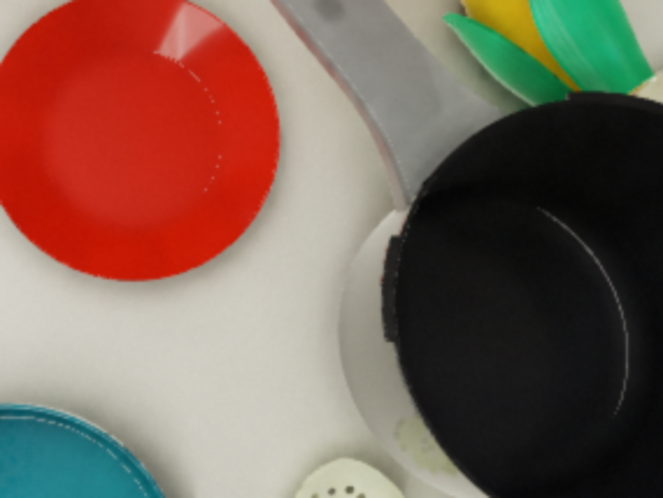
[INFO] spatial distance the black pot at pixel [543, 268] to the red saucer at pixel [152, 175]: 13.9 cm.
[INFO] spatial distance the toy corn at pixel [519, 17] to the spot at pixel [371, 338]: 12.3 cm.
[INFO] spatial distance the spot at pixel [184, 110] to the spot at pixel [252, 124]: 2.4 cm.
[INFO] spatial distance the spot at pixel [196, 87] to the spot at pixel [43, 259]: 8.0 cm.
